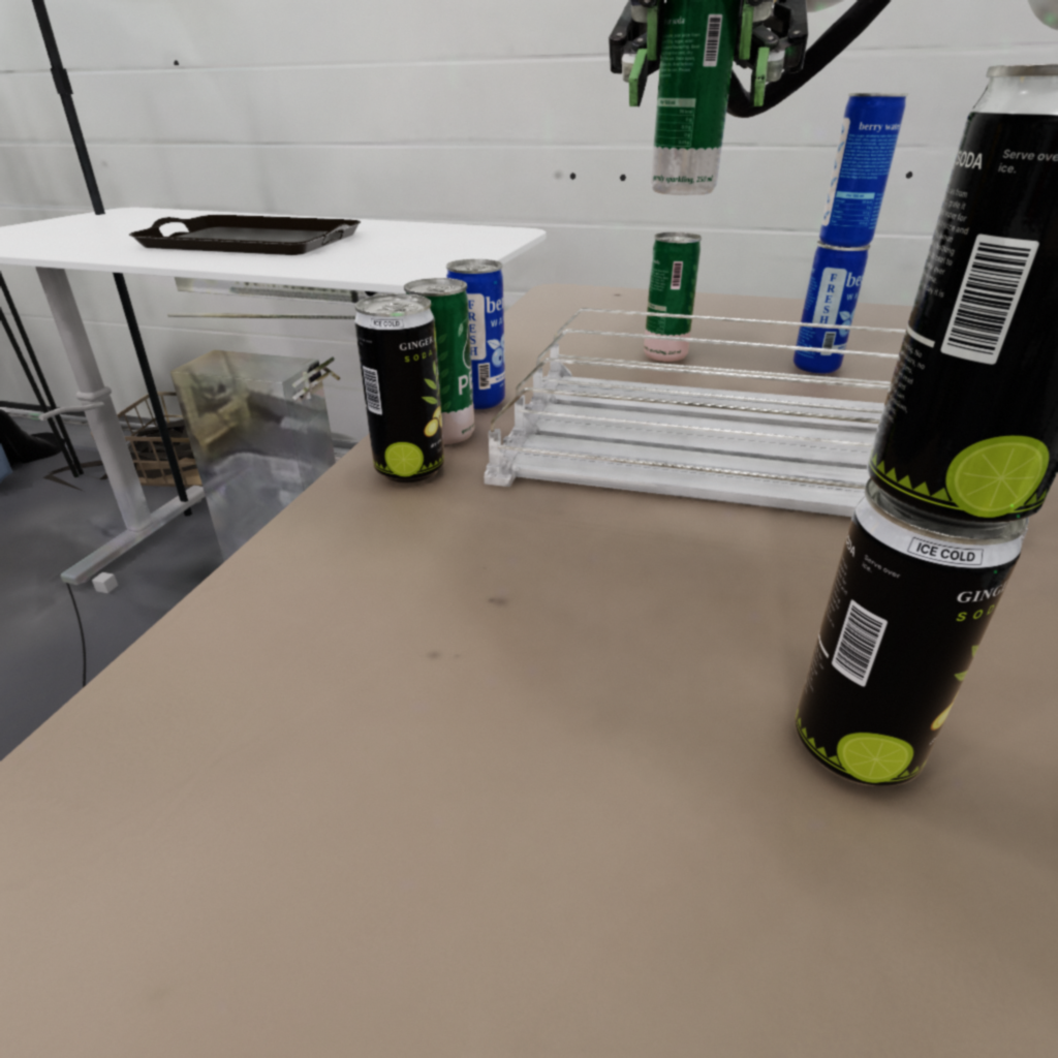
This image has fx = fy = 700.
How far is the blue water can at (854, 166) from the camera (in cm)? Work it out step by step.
Physical size ≈ 5.2 cm
Edge pixels: (833, 162), (889, 173)
Size in the image = √((889 - 833)² + (173 - 162)²) = 57 px
Depth = focal length × physical size / size in the image = 700 × 5.2 / 57 = 63.9 cm
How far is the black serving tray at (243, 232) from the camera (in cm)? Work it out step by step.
Physical size ≈ 41.3 cm
Edge pixels: (141, 230), (345, 238)
Size in the image = √((345 - 141)² + (238 - 230)²) = 204 px
Depth = focal length × physical size / size in the image = 700 × 41.3 / 204 = 141.7 cm
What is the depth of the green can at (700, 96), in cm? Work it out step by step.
Physical size ≈ 5.2 cm
Edge pixels: (657, 93), (728, 99)
Size in the image = √((728 - 657)² + (99 - 93)²) = 71 px
Depth = focal length × physical size / size in the image = 700 × 5.2 / 71 = 51.3 cm
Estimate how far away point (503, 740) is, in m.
0.336
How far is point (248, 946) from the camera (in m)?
0.255
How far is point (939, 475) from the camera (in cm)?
23.2
